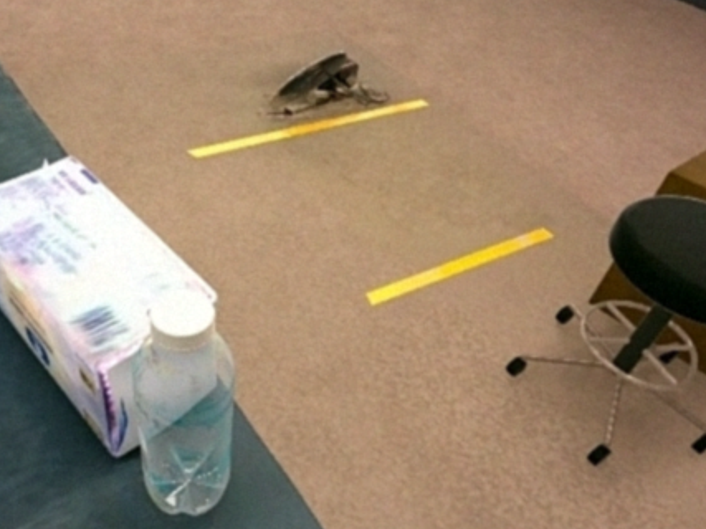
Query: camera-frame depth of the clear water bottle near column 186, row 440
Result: approximately 310 mm
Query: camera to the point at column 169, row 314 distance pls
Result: approximately 281 mm
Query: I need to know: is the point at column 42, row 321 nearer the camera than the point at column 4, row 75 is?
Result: yep
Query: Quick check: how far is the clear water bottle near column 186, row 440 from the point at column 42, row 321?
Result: approximately 145 mm
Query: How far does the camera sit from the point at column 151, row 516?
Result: approximately 371 mm
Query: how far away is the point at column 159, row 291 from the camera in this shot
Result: approximately 387 mm
